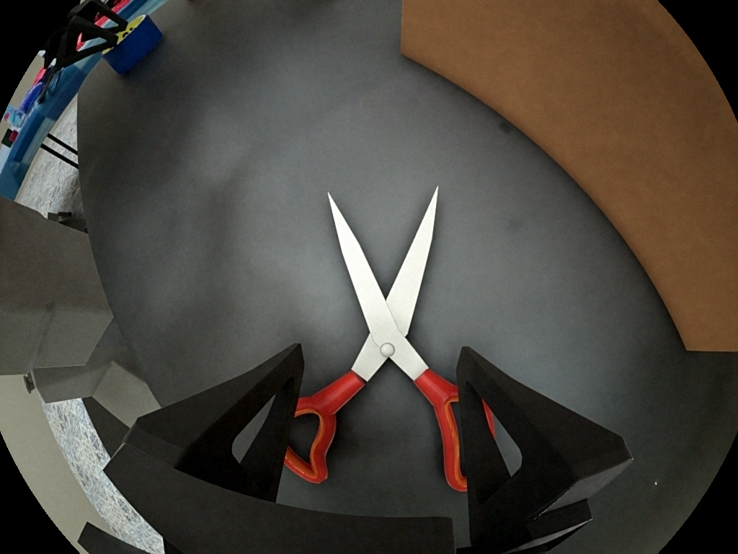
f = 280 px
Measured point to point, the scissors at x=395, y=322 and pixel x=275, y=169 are 112 millimetres apart.
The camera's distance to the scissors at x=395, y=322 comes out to 126 millimetres.
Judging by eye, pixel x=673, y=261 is 99 millimetres from the camera.
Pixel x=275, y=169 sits 151 millimetres from the camera.
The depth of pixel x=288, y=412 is 95 millimetres.
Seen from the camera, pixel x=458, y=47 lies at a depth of 124 millimetres.
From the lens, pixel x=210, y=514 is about 29 millimetres away.
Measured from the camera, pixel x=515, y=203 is 140 millimetres away.
